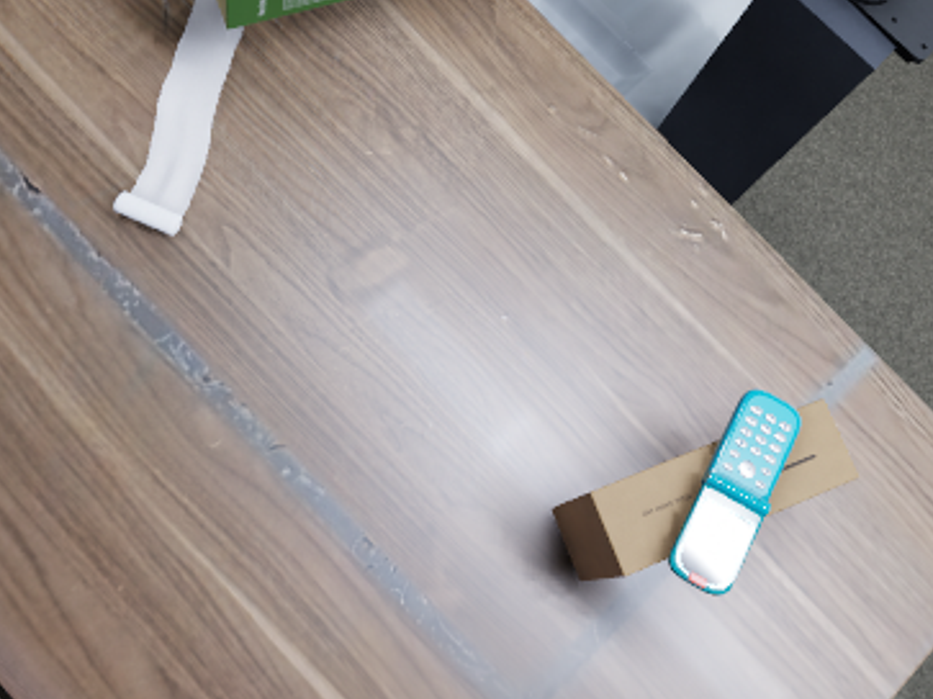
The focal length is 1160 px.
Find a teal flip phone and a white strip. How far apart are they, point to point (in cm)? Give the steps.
Teal flip phone: pixel (720, 553), depth ≈ 82.9 cm
White strip: pixel (178, 114), depth ≈ 102.1 cm
Difference in the image plane ≈ 55.9 cm
Depth difference = 102.1 − 82.9 = 19.2 cm
Distance = √(difference in the image plane² + depth difference²) = √(55.9² + 19.2²) = 59.1 cm
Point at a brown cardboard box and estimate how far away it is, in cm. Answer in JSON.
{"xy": [620, 517], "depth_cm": 84.9}
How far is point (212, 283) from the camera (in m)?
0.989
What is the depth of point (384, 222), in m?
1.026
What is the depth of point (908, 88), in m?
2.146
